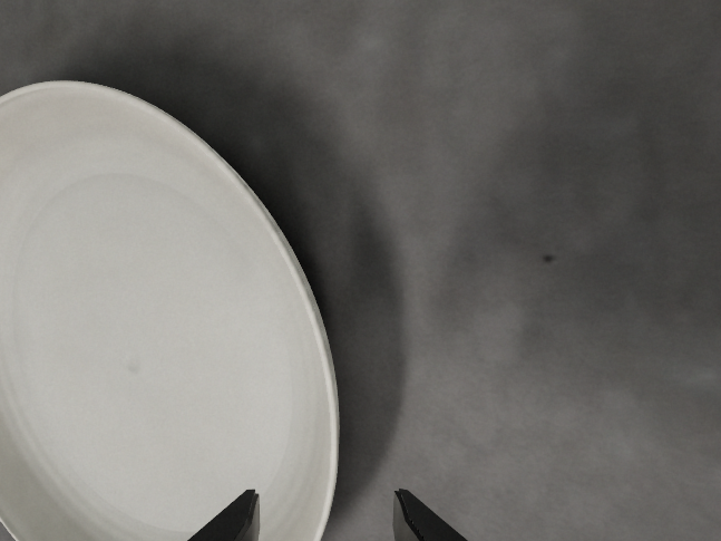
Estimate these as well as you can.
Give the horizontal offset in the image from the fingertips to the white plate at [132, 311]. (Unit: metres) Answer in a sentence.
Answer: The sideways correction needed to align the end effector with the white plate at [132, 311] is 0.07 m left.
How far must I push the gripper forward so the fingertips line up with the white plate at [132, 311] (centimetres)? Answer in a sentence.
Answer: In the pointing direction, the distance still to close between the jaws and the white plate at [132, 311] is 9 cm.
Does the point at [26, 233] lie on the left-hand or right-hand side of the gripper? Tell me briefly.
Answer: The point at [26, 233] lies to the gripper's left.
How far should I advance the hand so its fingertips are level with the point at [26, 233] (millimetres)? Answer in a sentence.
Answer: In the gripper's forward direction, the gap from the tips to the point at [26, 233] measures 118 mm.
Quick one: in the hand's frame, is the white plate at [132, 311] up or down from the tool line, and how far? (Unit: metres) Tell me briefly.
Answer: Move 0.02 m up.
